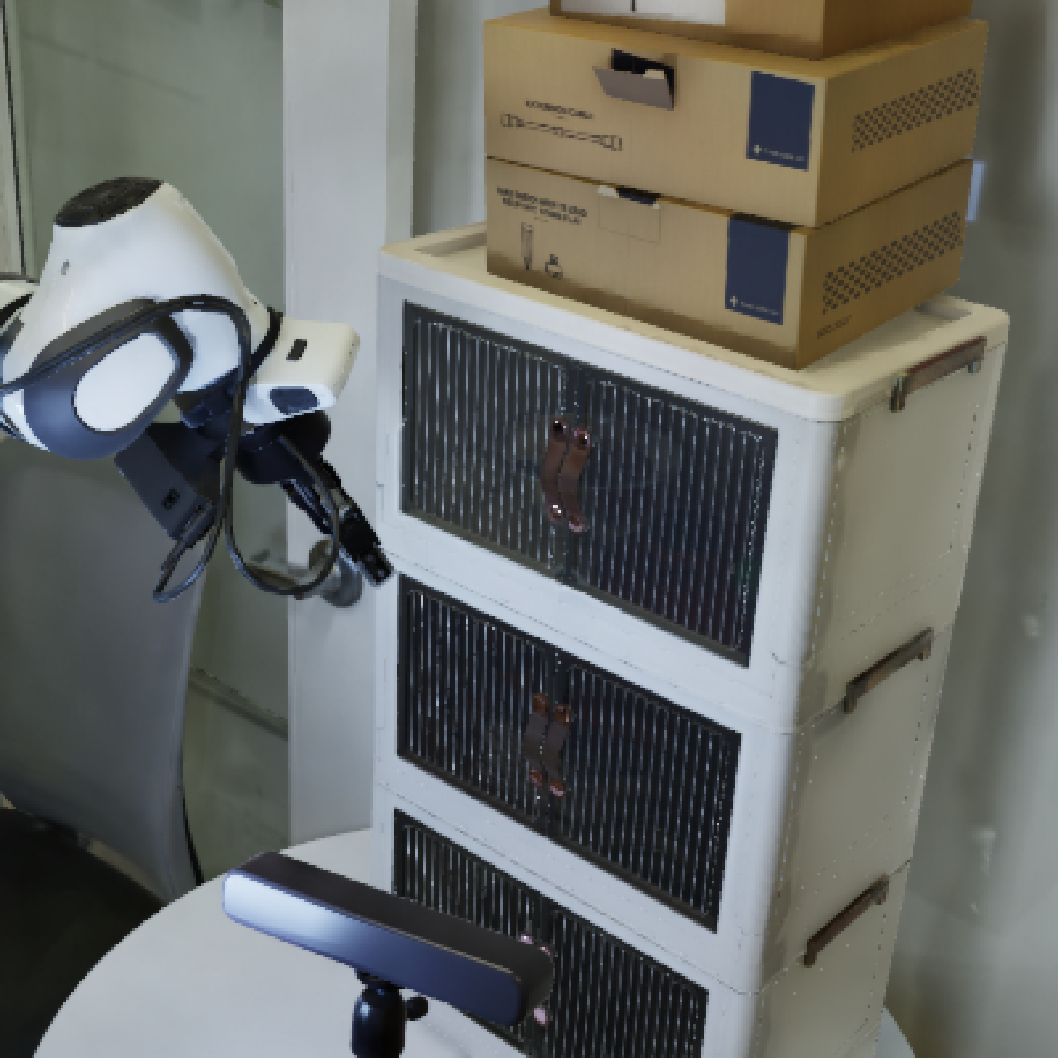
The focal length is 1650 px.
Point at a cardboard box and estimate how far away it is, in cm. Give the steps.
Location: (659, 133)
Edges: (484, 110), (975, 125)
Span in pixels = sqrt((975 - 484)^2 + (125 - 110)^2) = 491 px
Physical span: about 40.3 cm
Distance from the camera = focal length * physical span / span in pixels = 1650 * 40.3 / 491 = 135.4 cm
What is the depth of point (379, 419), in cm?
149.6
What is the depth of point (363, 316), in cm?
191.6
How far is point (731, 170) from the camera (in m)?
1.227
